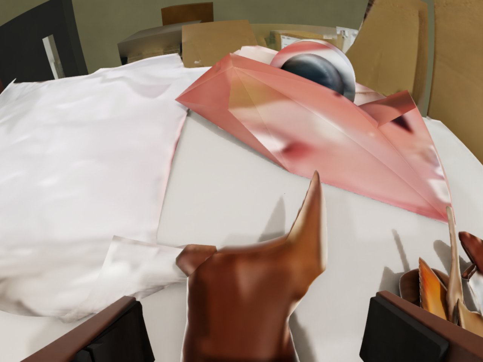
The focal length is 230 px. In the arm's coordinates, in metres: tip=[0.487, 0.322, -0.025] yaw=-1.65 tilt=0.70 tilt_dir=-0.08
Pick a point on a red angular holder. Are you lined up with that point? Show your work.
Red angular holder: at (256, 103)
Where the gripper would land if lowered vertically: (257, 343)
Offset right in the image ≈ 0.005 m
Offset up in the image ≈ 0.161 m
Image right, in the arm's axes = (cos(yaw), sin(yaw)) = (cos(-1.65), sin(-1.65)) = (-0.079, -0.997)
Image up, in the arm's axes = (-sin(yaw), cos(yaw)) = (0.997, -0.079)
Move = offset right * image right + offset up * image up = 0.005 * (-0.079, -0.997) + 0.161 * (0.997, -0.079) = (0.160, -0.018) m
Goal = tip + move = (0.487, 0.322) + (0.160, -0.018) = (0.647, 0.304) m
Distance to move = sqrt(0.160^2 + (-0.018)^2) = 0.161 m
Lined up (within 0.02 m)? 0.161 >= 0.02, so no
